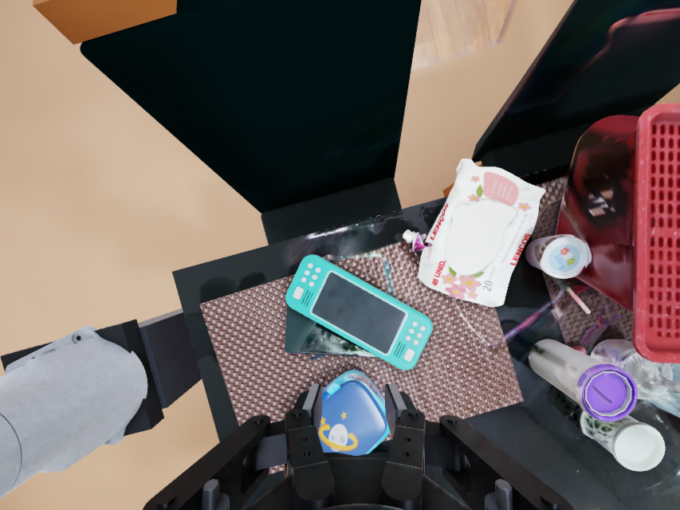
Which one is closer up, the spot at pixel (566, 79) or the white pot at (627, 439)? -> The white pot at (627, 439).
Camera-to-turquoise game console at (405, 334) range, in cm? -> Approximately 37.8 cm.
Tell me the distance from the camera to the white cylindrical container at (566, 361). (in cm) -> Approximately 33.0 cm.
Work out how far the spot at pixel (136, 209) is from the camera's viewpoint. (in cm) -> Approximately 125.8 cm.
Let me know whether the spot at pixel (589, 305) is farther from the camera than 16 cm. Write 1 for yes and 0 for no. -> 1
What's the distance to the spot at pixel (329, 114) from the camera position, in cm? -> Approximately 48.3 cm.
